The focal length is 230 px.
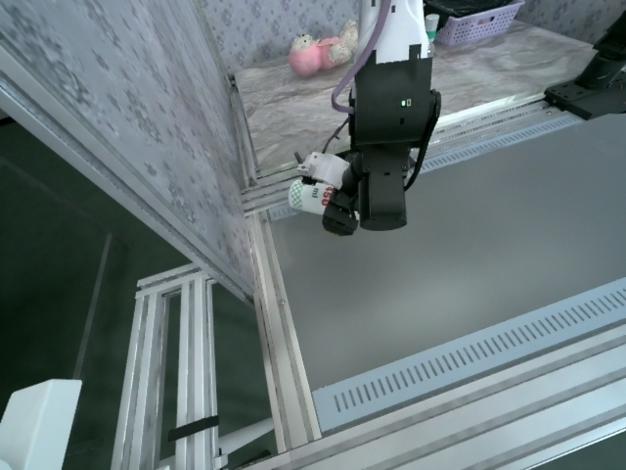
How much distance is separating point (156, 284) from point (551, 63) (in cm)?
118.6

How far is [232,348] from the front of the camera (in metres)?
1.116

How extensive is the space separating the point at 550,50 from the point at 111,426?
7.202ft

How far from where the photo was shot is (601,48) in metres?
0.534

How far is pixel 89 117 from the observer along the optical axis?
0.495 ft

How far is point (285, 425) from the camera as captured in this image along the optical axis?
1.045ft

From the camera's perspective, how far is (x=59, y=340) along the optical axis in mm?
1256

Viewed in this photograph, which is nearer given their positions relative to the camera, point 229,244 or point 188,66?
point 229,244

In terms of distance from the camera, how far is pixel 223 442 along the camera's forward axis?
1.843 feet

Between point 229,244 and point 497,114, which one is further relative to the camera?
point 497,114

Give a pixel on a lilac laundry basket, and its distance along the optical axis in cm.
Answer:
(504, 24), 84.8 cm

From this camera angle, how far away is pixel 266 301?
41.1 cm

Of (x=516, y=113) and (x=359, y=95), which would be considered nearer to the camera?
(x=359, y=95)

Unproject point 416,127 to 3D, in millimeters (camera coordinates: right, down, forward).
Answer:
(99, -103, 221)

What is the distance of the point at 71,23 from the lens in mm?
163

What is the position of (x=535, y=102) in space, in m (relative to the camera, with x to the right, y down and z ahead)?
(0.604, -0.360, 0.624)

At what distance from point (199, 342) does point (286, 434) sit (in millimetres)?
177

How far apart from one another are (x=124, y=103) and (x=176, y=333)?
129.4cm
